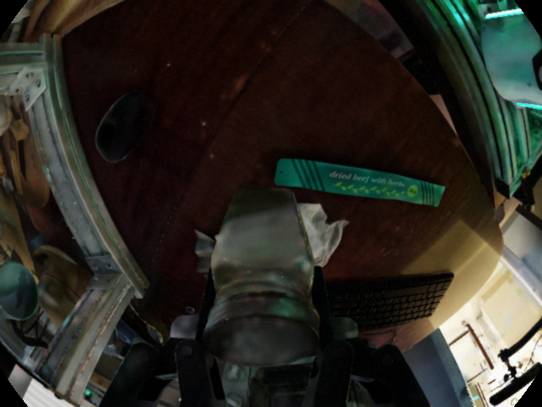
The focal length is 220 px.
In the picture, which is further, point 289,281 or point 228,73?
point 228,73

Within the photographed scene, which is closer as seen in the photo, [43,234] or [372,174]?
[372,174]

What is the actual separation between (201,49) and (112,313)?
1.218 ft

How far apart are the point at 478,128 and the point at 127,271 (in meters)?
0.64

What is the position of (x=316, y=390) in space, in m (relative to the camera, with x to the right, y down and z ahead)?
(0.016, 0.064, 0.054)

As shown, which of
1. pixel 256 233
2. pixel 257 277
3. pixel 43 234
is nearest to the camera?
pixel 257 277

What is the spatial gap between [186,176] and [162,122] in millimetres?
75

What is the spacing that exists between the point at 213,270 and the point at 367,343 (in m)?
0.53

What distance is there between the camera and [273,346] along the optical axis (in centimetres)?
6.7

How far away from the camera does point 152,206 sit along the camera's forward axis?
0.912 ft

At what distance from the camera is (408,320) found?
1.206ft

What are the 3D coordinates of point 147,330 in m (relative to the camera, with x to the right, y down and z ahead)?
(-0.308, 0.317, 0.421)

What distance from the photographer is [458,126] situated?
304 mm

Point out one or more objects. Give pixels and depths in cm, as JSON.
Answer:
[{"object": "long teal strip", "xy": [351, 183], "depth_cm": 24.7}]

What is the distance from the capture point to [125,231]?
0.977 ft

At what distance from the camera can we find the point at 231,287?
75mm

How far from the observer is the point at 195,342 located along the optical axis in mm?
67

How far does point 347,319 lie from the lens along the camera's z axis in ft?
0.26
